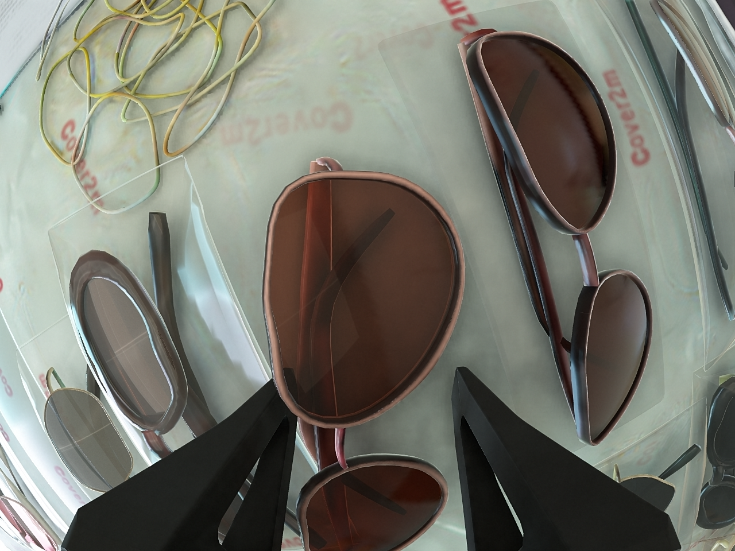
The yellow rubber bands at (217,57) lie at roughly 106 mm from the camera.
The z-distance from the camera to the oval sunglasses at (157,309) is 95 mm.
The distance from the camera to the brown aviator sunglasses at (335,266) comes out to 80 mm.
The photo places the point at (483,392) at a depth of 86 mm.
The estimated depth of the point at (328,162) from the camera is 82 mm.
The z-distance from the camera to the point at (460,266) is 97 mm.
